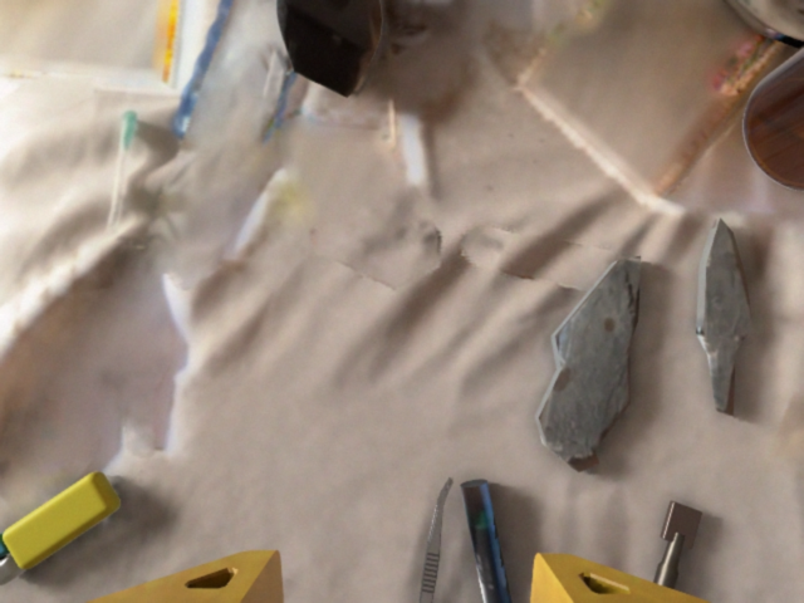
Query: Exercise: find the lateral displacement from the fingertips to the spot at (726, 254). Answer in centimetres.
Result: Estimate: 15.8 cm right.
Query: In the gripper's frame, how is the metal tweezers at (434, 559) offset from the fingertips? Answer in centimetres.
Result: Shift 1.4 cm right, 12.6 cm down and 13.3 cm forward.
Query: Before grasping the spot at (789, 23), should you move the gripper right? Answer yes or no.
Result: Yes.
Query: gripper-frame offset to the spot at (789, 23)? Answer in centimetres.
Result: Measured from the fingertips in the tool frame, the spot at (789, 23) lies 19.8 cm right, 11.0 cm up and 25.1 cm forward.
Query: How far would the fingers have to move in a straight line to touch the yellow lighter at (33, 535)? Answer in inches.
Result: The gap is 9.4 in.
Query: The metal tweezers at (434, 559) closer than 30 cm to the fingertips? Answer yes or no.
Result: Yes.
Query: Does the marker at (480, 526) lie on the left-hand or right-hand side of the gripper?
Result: Looks like right.
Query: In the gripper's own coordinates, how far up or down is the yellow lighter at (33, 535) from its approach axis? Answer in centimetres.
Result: Shift 11.1 cm down.
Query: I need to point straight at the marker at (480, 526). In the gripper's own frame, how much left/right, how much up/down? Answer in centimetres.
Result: Go 3.5 cm right and 10.9 cm down.
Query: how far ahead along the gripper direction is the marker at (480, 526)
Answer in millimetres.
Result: Still 135 mm.
